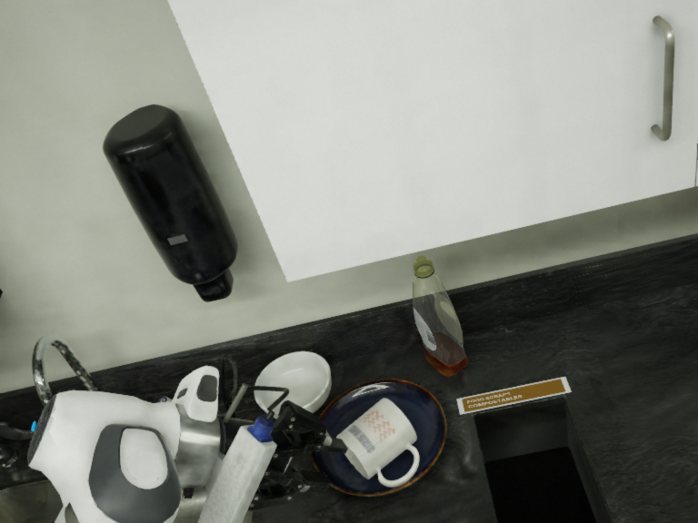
The clear soap bottle at pixel 440,310 is at a depth of 41.2 inches.
Of the gooseneck faucet spout at pixel 38,352 and the point at 323,198, the one in front from the camera's view is the point at 323,198.
Of the two, the point at 371,222 and the white mug at pixel 365,439, the one nearest the camera is the point at 371,222.
Between the point at 148,54 and the point at 321,298, the one lying at greater depth is the point at 321,298.
From where the picture was taken, the point at 453,263 is about 44.0 inches away.
The gooseneck faucet spout at pixel 38,352 and the white mug at pixel 365,439 sit about 19.8 inches from each other.
